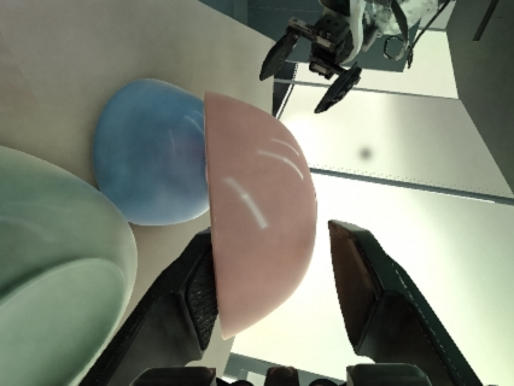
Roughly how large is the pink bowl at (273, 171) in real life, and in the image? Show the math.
Actual size ≈ 8.9 cm
Opposite edges: (256, 107), (270, 313)
Apparent size = sqrt((270 - 256)^2 + (313 - 107)^2) = 206 px
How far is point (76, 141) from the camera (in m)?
0.121
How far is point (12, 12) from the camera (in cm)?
8.9
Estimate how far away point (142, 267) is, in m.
0.193
